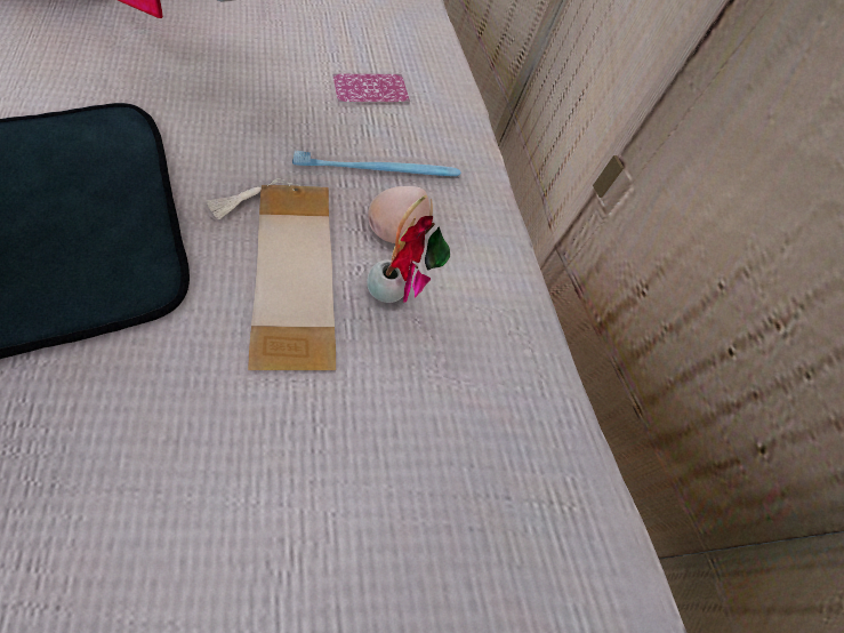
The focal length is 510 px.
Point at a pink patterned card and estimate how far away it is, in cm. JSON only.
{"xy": [344, 94], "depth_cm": 65.3}
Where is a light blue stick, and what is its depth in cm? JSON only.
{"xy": [299, 159], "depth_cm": 56.9}
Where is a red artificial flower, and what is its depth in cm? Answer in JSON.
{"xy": [404, 248], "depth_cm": 42.5}
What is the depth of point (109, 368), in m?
0.420
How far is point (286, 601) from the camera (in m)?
0.343
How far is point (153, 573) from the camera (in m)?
0.344
